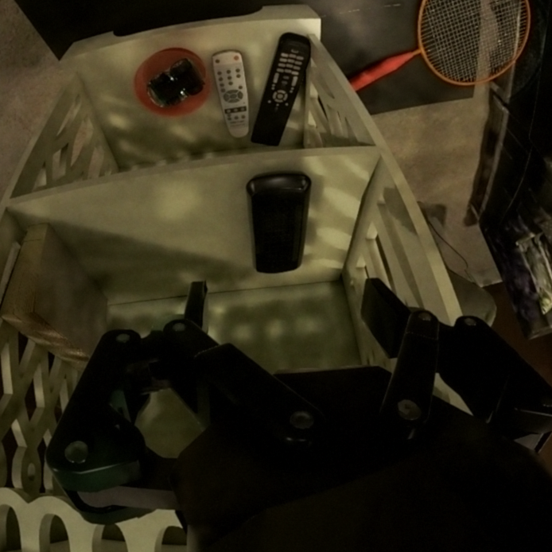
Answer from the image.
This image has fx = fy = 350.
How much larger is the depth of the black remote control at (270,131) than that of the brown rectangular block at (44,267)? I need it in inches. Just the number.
11.8

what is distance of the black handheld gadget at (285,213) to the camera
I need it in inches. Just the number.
13.0

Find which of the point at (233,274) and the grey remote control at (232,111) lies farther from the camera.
grey remote control at (232,111)

